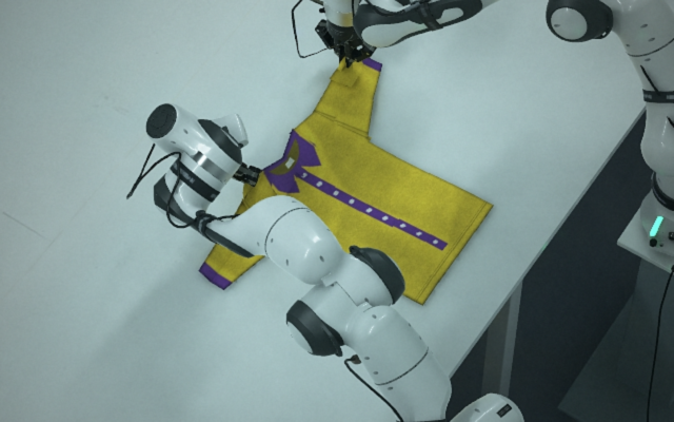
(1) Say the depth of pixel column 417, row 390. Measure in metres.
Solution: 3.78
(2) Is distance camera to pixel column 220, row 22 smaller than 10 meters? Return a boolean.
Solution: True
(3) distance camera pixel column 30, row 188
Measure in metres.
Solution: 4.42
